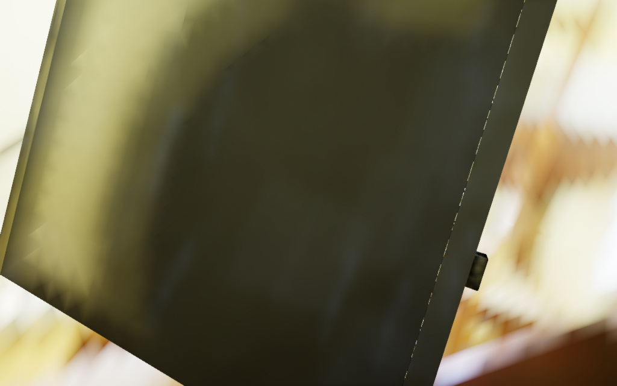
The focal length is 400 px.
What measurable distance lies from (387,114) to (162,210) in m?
1.37

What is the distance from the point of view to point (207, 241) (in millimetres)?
2174

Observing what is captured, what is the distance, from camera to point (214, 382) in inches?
83.36

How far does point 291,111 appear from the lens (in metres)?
2.02

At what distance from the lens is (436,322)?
1.71m

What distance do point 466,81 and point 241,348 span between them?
1.68m

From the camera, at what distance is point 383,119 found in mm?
1840

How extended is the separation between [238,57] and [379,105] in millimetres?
832

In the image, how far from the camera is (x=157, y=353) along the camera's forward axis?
2267 mm

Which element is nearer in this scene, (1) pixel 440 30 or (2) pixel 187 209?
(1) pixel 440 30

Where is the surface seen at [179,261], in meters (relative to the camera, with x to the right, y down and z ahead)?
(-0.724, 0.383, 2.240)

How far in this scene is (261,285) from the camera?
2.04 m

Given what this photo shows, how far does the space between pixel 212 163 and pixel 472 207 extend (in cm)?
132.9

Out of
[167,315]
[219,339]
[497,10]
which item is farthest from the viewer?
[167,315]

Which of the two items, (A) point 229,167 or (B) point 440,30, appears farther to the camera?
(A) point 229,167

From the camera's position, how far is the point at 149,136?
2.37 meters

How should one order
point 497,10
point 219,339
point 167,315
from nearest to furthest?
point 497,10 < point 219,339 < point 167,315

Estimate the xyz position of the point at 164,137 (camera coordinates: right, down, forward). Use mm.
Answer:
(-833, -320, 2320)

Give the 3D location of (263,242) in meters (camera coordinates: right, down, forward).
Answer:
(-0.233, 0.251, 2.046)

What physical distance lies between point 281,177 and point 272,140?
19.4cm

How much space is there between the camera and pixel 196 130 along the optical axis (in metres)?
2.24

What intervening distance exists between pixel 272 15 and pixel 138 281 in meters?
1.67

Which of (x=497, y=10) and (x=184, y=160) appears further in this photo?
(x=184, y=160)
